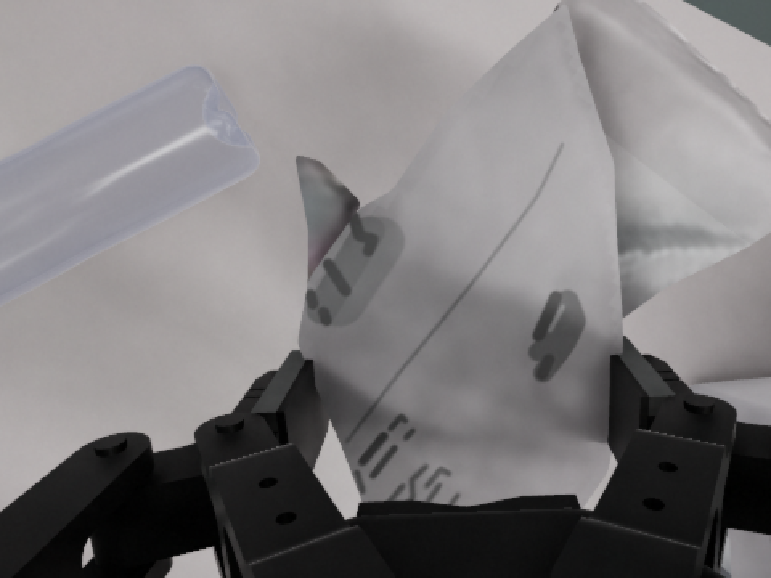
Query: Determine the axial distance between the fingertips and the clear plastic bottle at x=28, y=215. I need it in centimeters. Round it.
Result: approx. 15 cm
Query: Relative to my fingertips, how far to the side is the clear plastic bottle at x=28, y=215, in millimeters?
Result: left by 200 mm
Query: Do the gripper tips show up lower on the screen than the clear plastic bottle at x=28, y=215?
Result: yes
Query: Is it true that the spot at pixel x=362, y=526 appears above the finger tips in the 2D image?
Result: no
